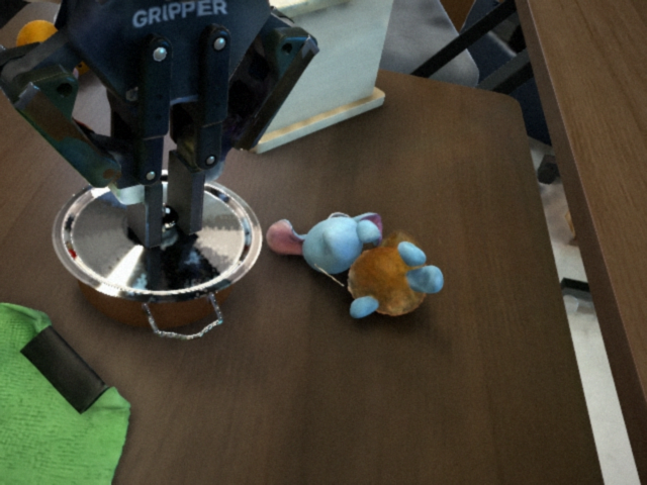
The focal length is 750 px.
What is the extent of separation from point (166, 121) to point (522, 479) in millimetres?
241

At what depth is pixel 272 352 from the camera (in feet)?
1.33

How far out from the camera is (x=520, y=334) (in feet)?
1.47

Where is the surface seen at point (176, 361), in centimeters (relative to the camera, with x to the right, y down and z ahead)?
(-7.6, 6.2, 39.0)

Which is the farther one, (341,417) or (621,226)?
(341,417)

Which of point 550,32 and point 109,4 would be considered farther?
point 550,32

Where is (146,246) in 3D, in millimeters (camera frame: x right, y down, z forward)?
(-81, 2, 343)

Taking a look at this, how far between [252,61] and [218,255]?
3.58 inches

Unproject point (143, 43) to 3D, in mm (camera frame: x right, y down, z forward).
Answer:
(-66, -72, 273)

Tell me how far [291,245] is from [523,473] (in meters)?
0.19

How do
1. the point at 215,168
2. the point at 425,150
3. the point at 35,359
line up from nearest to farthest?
1. the point at 215,168
2. the point at 35,359
3. the point at 425,150

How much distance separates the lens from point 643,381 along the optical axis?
0.25m

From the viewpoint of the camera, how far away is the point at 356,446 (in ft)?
1.21

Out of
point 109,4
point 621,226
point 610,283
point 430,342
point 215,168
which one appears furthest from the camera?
point 430,342

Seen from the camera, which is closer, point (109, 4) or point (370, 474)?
point (109, 4)

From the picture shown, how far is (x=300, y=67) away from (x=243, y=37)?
0.03m

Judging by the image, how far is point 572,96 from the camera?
41.1 centimetres

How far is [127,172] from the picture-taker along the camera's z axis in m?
0.31

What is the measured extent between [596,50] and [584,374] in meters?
1.06

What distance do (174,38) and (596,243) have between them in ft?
0.62

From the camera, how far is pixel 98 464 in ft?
1.10

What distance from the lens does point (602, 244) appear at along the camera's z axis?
30.9 cm

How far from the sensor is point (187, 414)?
36.6 cm
